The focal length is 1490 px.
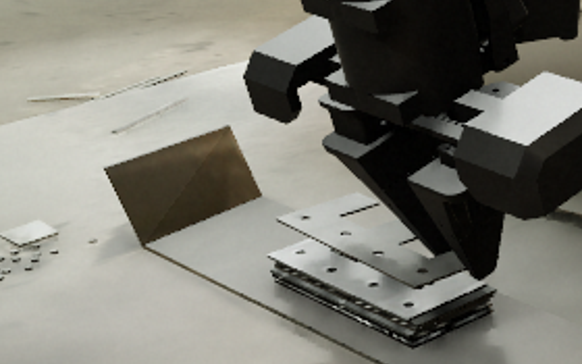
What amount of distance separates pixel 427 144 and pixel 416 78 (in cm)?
6.8

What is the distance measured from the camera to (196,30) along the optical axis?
47.96 inches

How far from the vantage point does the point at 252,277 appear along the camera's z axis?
0.731 meters

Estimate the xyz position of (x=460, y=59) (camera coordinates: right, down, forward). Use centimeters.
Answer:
(6.7, -4.8, 58.2)

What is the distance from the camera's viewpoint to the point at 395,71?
0.577m

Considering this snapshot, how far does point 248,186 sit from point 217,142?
0.030 metres

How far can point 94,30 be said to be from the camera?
4.081ft

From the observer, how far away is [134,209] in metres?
0.786

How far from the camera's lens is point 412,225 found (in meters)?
0.644

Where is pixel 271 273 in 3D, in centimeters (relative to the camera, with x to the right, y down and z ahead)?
(-1.0, 4.5, 73.4)

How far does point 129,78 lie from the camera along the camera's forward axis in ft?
3.620

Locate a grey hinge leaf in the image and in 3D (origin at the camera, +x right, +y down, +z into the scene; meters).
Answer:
(366, 240), at (0.034, 0.026, 0.674)

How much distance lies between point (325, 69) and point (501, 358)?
0.146 metres

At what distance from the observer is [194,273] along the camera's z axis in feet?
2.449
